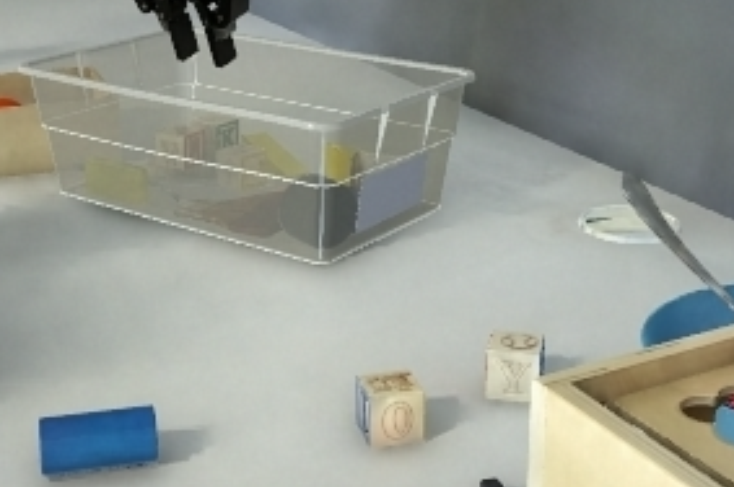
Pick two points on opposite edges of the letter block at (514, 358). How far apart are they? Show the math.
Actual size ≈ 4.0 cm
Edge pixels: (511, 401), (517, 332)
Apparent size = √((517 − 511)² + (401 − 332)²) = 69 px
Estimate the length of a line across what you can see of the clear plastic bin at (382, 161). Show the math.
Actual size ≈ 33.1 cm
Edge pixels: (39, 111), (446, 174)
Apparent size = √((446 − 39)² + (174 − 111)²) = 412 px
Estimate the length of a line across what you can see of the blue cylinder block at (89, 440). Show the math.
Actual size ≈ 5.8 cm
Edge pixels: (38, 447), (157, 432)
Apparent size = √((157 − 38)² + (447 − 432)²) = 120 px
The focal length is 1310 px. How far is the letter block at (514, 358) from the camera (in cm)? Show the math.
Distance = focal length × actual size ÷ apparent size = 1310 × 4.0 ÷ 69 = 75.9 cm
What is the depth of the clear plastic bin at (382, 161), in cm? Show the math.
Distance = focal length × actual size ÷ apparent size = 1310 × 33.1 ÷ 412 = 105.2 cm
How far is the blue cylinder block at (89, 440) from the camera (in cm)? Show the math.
Distance = focal length × actual size ÷ apparent size = 1310 × 5.8 ÷ 120 = 63.3 cm
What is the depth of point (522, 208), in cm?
106.7
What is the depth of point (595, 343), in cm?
82.2
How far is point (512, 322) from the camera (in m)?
0.85
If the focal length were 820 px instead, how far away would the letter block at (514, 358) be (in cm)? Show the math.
Distance = focal length × actual size ÷ apparent size = 820 × 4.0 ÷ 69 = 47.5 cm
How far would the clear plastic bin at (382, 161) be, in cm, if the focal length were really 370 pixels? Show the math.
Distance = focal length × actual size ÷ apparent size = 370 × 33.1 ÷ 412 = 29.7 cm
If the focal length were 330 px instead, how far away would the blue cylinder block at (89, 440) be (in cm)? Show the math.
Distance = focal length × actual size ÷ apparent size = 330 × 5.8 ÷ 120 = 15.9 cm
